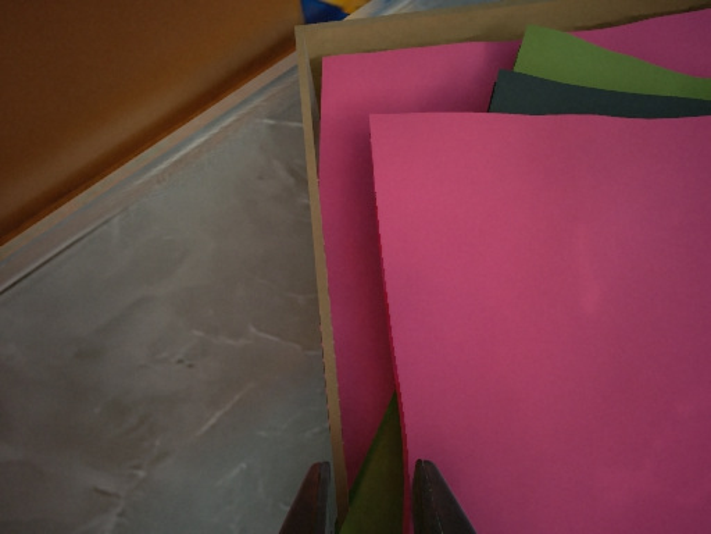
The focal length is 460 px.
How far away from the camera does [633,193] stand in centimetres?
11.8

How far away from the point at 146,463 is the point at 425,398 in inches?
4.88

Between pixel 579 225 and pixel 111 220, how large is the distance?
0.194m

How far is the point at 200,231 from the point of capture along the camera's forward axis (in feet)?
0.669

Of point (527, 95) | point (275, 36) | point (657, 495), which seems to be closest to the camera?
point (657, 495)

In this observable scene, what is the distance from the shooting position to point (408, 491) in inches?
4.21

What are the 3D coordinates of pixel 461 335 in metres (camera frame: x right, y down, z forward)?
(0.026, 0.017, 0.111)

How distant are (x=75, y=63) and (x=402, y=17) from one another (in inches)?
5.19

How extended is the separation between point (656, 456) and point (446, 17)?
0.491 feet

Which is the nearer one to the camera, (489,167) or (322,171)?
(489,167)

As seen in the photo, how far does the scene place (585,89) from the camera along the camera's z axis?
131 mm

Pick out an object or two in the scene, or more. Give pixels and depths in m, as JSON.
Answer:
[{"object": "black rectangular sheet", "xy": [560, 100], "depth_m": 0.130}]

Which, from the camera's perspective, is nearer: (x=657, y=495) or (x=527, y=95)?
(x=657, y=495)

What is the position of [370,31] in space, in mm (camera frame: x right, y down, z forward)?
(5, -86, 166)

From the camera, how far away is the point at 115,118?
21.7 cm

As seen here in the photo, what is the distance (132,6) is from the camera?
0.181 metres

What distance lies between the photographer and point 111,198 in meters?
0.214

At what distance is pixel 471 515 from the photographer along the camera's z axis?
101 millimetres
